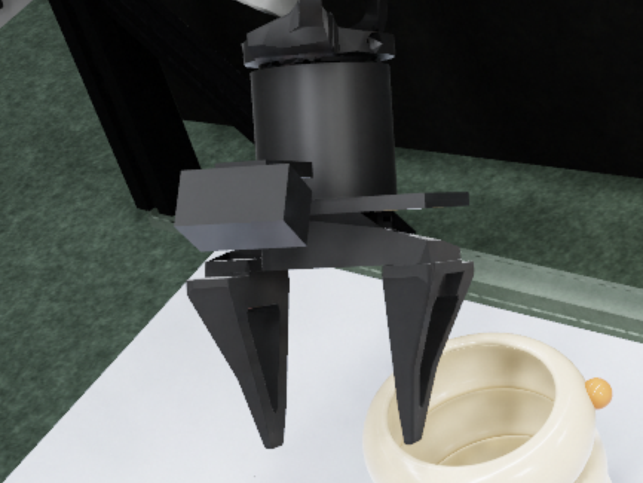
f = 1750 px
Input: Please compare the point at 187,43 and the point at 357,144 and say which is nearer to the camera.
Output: The point at 357,144.
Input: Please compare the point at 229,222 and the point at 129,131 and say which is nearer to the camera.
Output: The point at 229,222.
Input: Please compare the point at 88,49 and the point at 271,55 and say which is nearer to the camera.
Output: The point at 271,55.
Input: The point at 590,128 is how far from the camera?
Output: 199 centimetres.
